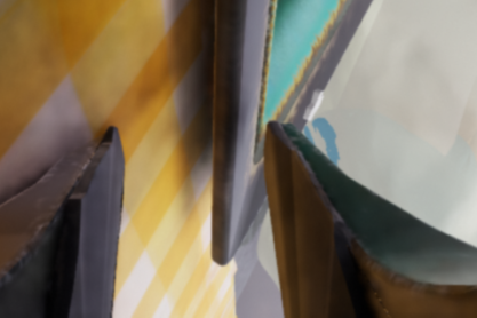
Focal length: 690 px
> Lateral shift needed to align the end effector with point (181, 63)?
Left: 0.3 cm
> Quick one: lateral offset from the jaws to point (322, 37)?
Right: 4.2 cm
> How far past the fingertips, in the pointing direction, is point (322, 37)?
7.2 cm
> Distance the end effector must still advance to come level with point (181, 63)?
2.1 cm
